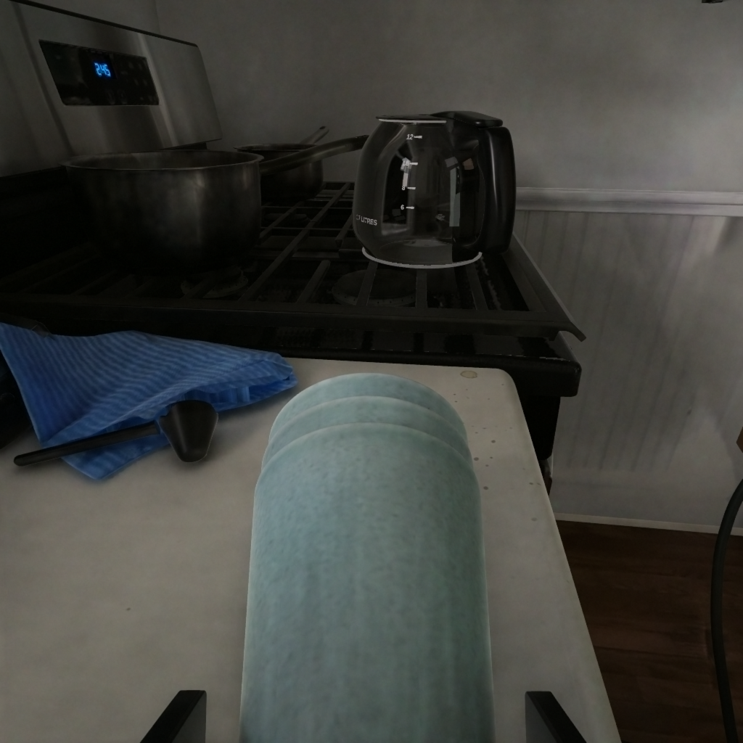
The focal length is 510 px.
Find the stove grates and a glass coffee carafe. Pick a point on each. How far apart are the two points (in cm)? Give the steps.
Stove grates: at (21, 288), depth ≈ 49.5 cm
Glass coffee carafe: at (414, 205), depth ≈ 48.0 cm
Gap across the image ≈ 38.8 cm
Depth gap = 49.5 − 48.0 = 1.5 cm
Distance = √(gap across the image² + depth gap²) = √(38.8² + 1.5²) = 38.8 cm
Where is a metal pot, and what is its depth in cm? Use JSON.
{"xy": [155, 238], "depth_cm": 46.5}
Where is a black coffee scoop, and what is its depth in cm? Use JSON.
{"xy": [194, 432], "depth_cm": 28.8}
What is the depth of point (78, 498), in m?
0.27
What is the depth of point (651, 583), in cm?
135.7
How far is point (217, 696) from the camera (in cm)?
18.0
